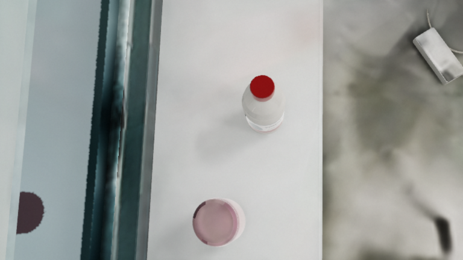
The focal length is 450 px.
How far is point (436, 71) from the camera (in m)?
1.137
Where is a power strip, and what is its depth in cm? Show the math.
Position in the image: (432, 50)
Edge pixels: (422, 33), (455, 78)
Size in the image = sqrt((455 - 422)**2 + (78 - 33)**2) = 56 px
Actual size ~ 13.9 cm
Distance from the camera = focal length * actual size / size in the image = 450 * 13.9 / 56 = 111.7 cm
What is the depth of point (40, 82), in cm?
50.6
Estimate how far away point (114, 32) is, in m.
0.735
